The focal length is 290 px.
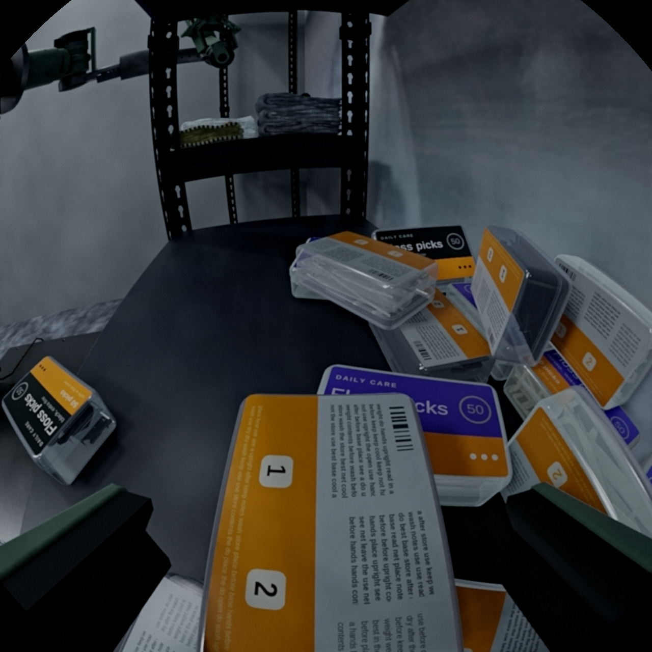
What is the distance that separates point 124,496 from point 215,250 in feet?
1.191

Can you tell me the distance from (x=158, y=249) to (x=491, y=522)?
66.22 inches

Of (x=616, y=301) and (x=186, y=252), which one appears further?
(x=186, y=252)

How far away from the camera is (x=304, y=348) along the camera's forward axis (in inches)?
7.67

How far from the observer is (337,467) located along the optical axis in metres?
0.065

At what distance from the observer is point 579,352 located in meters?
0.118

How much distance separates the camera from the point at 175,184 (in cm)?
40.9

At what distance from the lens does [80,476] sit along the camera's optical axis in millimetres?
100

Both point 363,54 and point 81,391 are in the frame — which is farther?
point 363,54

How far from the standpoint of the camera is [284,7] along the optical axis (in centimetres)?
25.2

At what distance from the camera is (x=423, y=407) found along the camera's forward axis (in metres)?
0.115

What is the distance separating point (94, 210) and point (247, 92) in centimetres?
101.5

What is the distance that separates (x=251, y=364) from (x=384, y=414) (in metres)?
0.122

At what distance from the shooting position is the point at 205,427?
0.139 m

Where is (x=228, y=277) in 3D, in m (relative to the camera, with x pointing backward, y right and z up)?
(-0.289, -0.104, 0.052)

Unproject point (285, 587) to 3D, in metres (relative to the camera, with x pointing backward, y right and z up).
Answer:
(-0.040, -0.008, -0.053)

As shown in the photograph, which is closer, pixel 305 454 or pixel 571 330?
pixel 305 454

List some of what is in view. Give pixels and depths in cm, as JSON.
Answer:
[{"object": "grey striped folded towels", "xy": [292, 100], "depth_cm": 38.3}, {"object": "clear floss pick box", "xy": [360, 271], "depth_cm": 15.9}]
